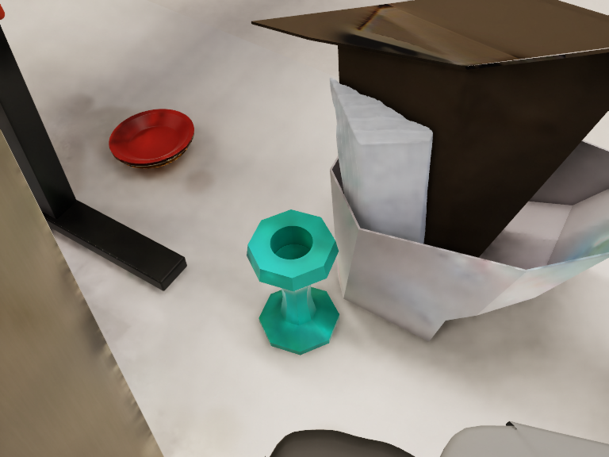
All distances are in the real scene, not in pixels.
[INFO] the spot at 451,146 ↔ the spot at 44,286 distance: 0.5 m.
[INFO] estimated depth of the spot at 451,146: 0.9 m.
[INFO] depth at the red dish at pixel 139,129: 1.5 m.
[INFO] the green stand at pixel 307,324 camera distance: 1.2 m.
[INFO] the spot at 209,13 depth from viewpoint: 1.8 m.
